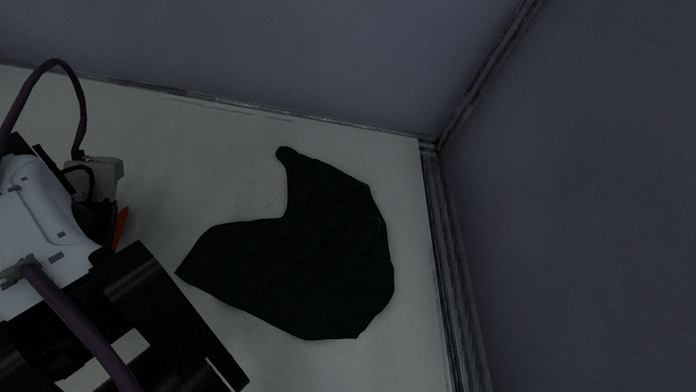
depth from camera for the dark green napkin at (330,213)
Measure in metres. 0.63
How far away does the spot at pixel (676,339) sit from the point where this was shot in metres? 0.34
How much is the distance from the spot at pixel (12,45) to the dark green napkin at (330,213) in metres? 0.79
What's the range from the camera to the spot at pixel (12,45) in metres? 0.72
